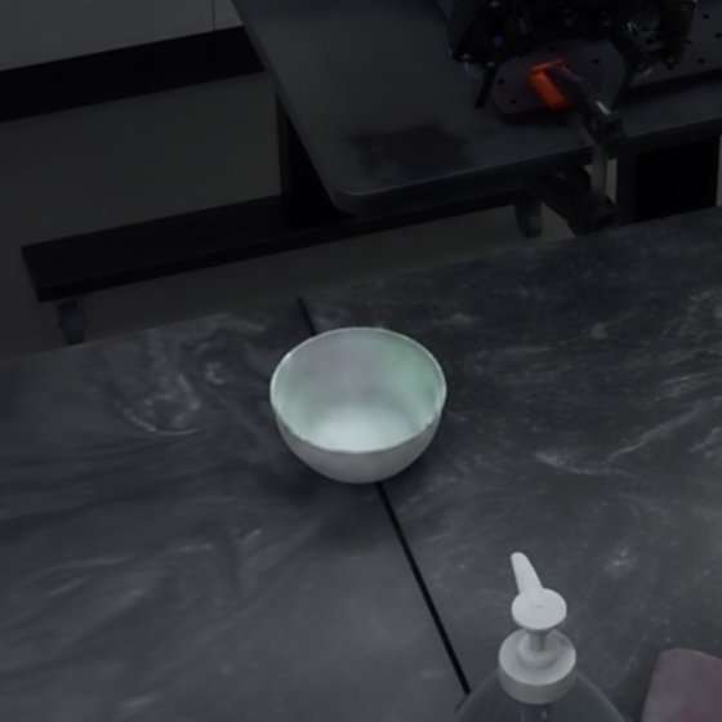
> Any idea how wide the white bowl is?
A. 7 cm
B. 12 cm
B.
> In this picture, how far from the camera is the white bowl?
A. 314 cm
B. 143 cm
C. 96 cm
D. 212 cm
D.
